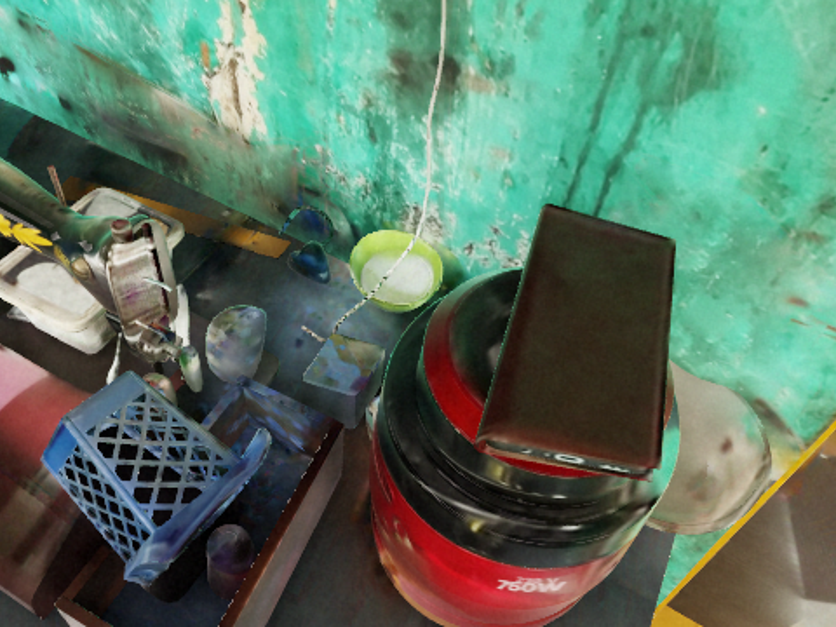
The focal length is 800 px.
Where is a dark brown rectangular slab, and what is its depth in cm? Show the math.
Position in the image: (591, 288)
Edge pixels: (507, 325), (666, 370)
Size in the image = √((666 - 507)² + (370 - 325)²) = 165 px
Physical size ≈ 9.1 cm
Depth = focal length × physical size / size in the image = 800 × 9.1 / 165 = 44.1 cm
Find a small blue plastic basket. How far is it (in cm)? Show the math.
Position in the image: (107, 401)
Edge pixels: (88, 398), (213, 522)
Size in the image = √((213 - 88)² + (522 - 398)²) = 176 px
Physical size ≈ 11.7 cm
Depth = focal length × physical size / size in the image = 800 × 11.7 / 176 = 53.2 cm
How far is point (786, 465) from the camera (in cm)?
76.3
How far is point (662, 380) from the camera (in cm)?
43.8
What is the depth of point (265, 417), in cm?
67.5
